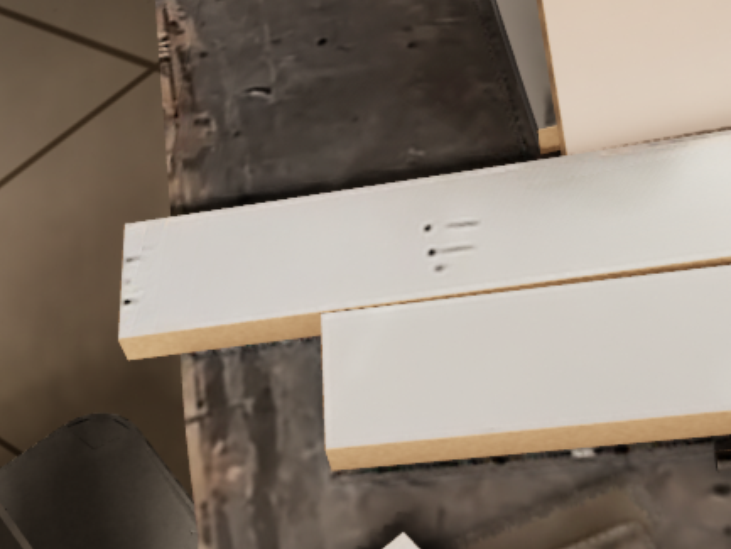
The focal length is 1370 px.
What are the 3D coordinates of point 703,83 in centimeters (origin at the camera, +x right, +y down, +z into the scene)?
(12.7, -7.3, 54.4)

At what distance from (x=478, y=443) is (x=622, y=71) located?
6.01 inches

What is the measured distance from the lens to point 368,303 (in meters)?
0.529

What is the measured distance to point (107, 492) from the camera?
1.129 meters

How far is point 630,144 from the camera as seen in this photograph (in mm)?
564

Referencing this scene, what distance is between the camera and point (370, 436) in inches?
19.39

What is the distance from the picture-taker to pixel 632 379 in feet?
1.614

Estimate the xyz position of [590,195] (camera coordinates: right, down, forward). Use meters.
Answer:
(0.086, -0.031, 0.546)

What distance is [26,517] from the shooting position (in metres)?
1.124

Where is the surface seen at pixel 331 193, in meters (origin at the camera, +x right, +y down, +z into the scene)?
(-0.014, -0.033, 0.568)

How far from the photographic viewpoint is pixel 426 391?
501mm

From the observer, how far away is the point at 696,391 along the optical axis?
19.12 inches

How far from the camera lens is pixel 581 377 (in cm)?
49.5
